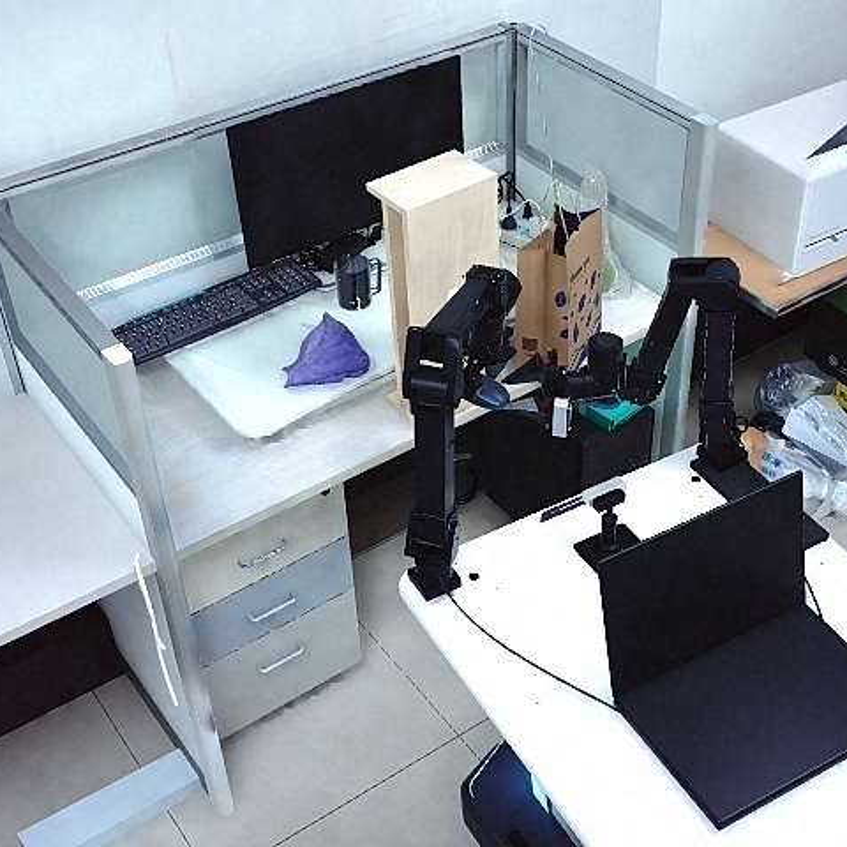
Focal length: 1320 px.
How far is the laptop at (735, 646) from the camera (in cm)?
187.5
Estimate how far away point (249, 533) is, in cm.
258.0
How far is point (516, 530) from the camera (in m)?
2.310
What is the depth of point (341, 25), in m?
2.729
